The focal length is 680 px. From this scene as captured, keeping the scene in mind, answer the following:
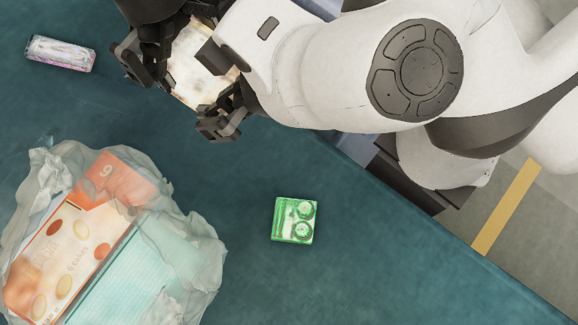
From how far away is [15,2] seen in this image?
43.43 inches

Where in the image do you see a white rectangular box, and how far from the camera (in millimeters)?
(76, 56), 1068 millimeters

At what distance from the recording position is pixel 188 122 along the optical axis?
42.42 inches

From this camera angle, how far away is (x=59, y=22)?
1101 mm

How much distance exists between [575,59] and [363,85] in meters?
0.203

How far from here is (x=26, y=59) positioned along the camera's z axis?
1082 millimetres

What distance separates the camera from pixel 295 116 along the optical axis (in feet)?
1.799

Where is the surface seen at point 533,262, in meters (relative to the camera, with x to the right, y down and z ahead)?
(0.658, 0.270, 1.835)

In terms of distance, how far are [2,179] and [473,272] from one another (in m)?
0.734

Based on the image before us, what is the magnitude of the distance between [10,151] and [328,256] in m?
0.512

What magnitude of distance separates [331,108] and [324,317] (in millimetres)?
602

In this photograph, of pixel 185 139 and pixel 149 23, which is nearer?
pixel 149 23

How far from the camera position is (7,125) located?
1.054 meters

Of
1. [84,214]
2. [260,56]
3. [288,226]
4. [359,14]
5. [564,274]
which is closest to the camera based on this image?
[359,14]

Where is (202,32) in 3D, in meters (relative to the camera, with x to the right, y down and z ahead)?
(-0.096, -0.144, 0.759)

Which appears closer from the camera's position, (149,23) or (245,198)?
(149,23)

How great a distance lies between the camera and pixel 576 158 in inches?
28.32

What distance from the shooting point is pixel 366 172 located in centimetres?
108.0
